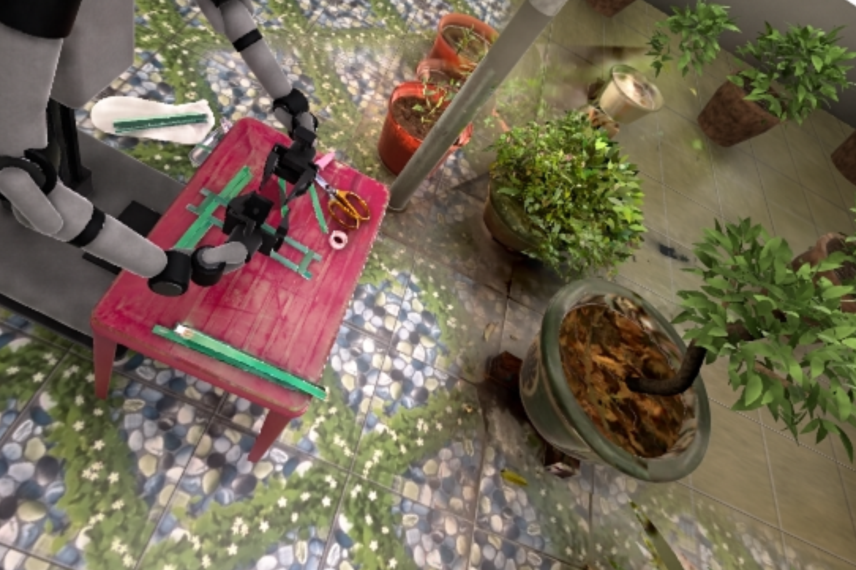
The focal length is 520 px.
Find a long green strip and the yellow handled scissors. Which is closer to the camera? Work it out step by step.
Long green strip: at (269, 368), depth ≈ 96.5 cm
Yellow handled scissors: at (327, 187), depth ≈ 124.7 cm
Depths: 96.5 < 124.7
Answer: long green strip
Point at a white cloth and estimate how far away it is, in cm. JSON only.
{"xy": [123, 105], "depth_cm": 170.3}
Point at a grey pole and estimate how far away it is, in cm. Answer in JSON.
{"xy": [509, 48], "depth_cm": 137.8}
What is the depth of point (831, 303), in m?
1.103
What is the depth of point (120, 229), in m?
0.769
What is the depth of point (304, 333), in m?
1.041
